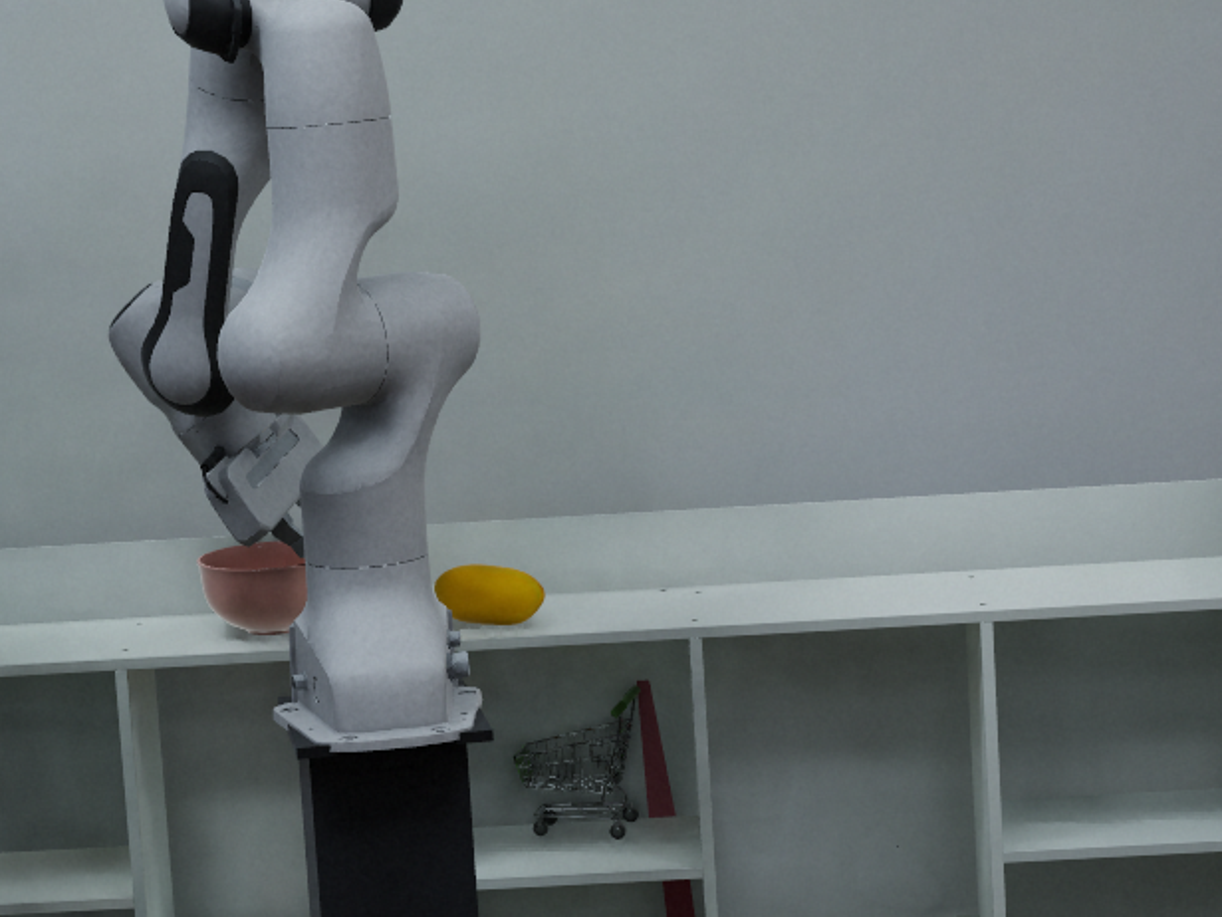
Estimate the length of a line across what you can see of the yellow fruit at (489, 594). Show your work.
True span ~ 5.8 cm
Edge pixels: (489, 566), (489, 625)
Apparent span = 625 - 566 = 59 px
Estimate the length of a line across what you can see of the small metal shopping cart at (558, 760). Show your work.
True span ~ 11.2 cm
Edge pixels: (514, 760), (624, 762)
Apparent span = sqrt((624 - 514)**2 + (762 - 760)**2) = 110 px
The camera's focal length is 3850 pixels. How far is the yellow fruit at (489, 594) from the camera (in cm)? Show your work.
Depth = focal length * true span / apparent span = 3850 * 5.8 / 59 = 378.5 cm
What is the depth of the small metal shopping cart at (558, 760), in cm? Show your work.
Depth = focal length * true span / apparent span = 3850 * 11.2 / 110 = 392.0 cm
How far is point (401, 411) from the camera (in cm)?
338.1
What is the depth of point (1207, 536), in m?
3.875
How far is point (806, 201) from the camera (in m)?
3.902
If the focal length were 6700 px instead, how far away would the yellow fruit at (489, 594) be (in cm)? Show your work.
Depth = focal length * true span / apparent span = 6700 * 5.8 / 59 = 658.6 cm
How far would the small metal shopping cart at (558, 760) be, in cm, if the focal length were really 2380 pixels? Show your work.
Depth = focal length * true span / apparent span = 2380 * 11.2 / 110 = 242.3 cm
